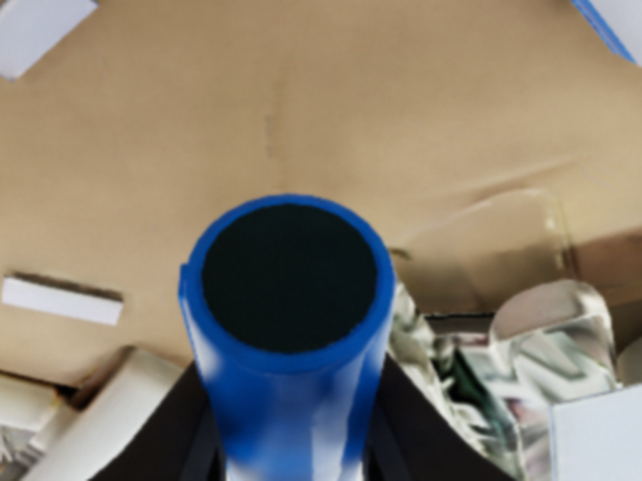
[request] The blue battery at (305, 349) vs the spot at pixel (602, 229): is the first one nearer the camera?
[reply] Yes.
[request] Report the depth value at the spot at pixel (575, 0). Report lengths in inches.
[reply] 4.3 in.
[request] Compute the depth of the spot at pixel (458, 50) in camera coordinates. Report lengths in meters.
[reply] 0.137 m.
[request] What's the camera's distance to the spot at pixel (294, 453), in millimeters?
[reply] 89 mm.
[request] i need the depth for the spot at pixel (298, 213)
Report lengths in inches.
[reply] 3.2 in.
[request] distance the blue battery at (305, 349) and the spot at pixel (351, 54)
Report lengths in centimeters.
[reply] 8.0 cm.
